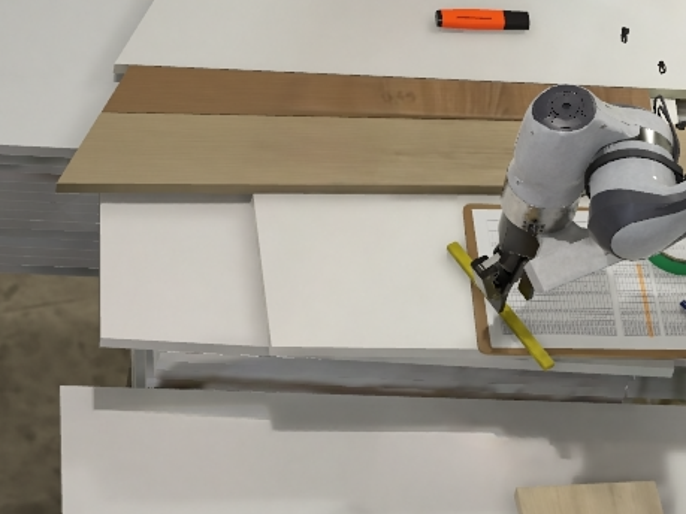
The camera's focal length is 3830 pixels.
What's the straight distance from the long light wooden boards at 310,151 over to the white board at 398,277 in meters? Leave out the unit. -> 0.20
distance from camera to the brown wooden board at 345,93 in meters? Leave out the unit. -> 4.68
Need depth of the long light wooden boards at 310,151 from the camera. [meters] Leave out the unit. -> 4.61
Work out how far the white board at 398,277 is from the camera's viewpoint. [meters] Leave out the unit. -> 4.54
